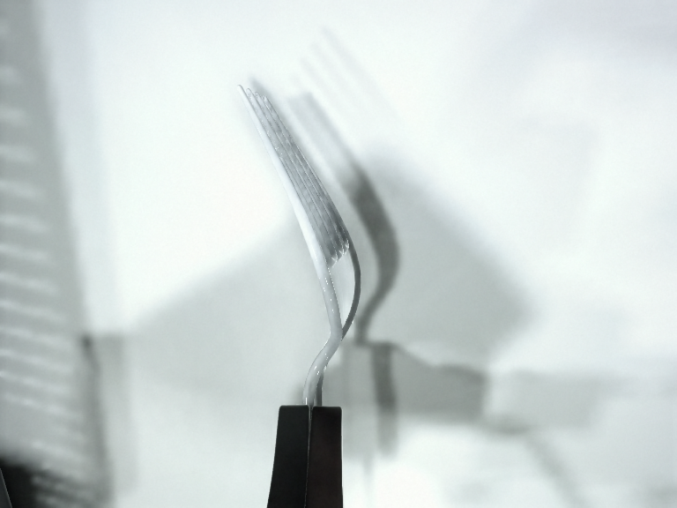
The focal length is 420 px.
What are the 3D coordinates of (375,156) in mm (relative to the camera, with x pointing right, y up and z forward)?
(10, 26, 111)

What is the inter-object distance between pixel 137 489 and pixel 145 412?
4.1 centimetres

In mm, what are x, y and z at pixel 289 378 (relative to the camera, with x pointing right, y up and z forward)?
(-16, -42, 140)

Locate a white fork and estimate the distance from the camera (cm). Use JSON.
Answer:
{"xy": [310, 212], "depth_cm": 8.5}

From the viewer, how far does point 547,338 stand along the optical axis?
0.127m

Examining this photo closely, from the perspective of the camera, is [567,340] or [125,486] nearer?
[567,340]

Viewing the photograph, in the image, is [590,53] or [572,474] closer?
[590,53]

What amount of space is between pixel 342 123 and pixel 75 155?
0.246 feet

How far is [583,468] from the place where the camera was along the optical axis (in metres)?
0.145

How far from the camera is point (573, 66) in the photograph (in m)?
0.099

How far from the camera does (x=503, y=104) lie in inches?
4.08

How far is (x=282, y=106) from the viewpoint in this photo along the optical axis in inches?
4.24

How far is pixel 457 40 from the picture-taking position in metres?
0.099

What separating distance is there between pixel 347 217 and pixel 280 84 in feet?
0.127

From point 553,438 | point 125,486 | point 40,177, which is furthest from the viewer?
point 125,486

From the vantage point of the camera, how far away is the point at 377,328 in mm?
130

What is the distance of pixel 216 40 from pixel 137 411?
0.412 ft

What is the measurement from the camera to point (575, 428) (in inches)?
5.45
